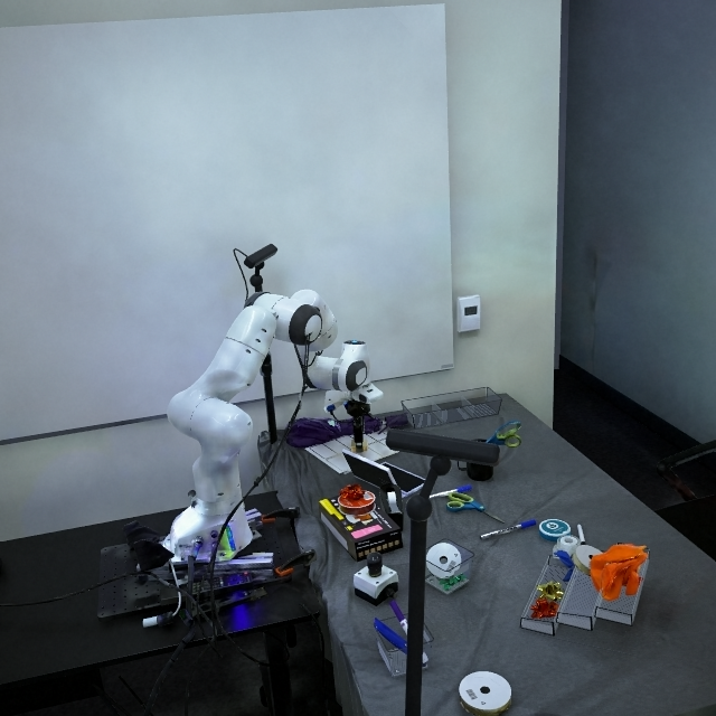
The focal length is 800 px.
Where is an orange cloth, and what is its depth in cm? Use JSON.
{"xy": [629, 565], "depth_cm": 171.1}
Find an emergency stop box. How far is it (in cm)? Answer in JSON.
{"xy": [377, 587], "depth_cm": 182.9}
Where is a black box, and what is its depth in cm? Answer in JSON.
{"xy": [374, 535], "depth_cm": 201.9}
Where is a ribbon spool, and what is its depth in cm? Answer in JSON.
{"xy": [482, 695], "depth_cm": 154.1}
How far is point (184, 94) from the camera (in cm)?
236.9
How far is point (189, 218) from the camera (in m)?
2.48
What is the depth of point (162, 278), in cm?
251.8
